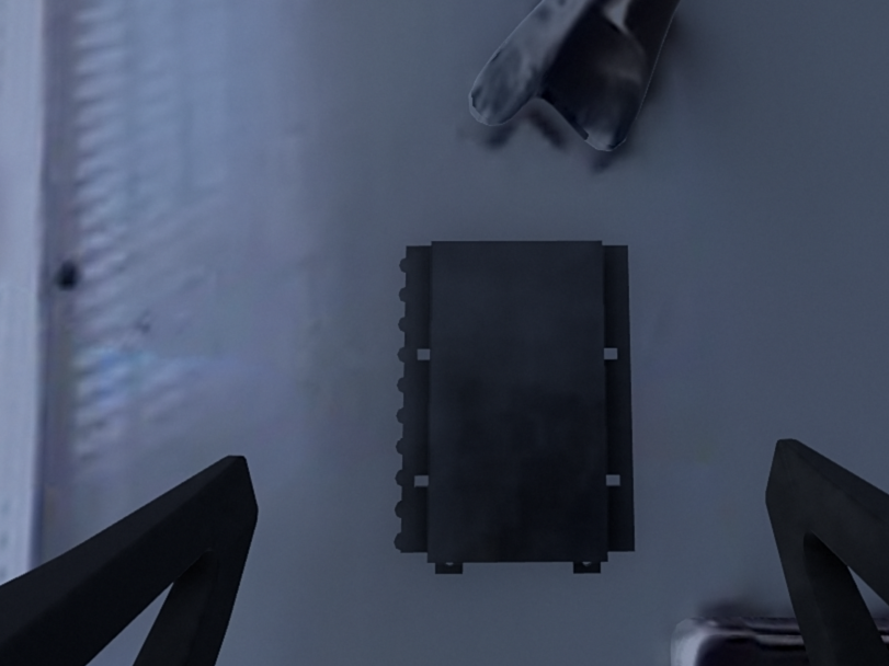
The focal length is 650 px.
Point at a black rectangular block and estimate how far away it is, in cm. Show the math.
Pixel: (489, 444)
Edge pixels: (514, 241), (514, 563)
Span in the image = 563 - 241 = 322 px
Real span ~ 9.0 cm
Distance = focal length * real span / span in the image = 650 * 9.0 / 322 = 18.2 cm
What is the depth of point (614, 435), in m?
0.192
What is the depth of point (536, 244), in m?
0.190
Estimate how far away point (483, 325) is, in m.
0.187
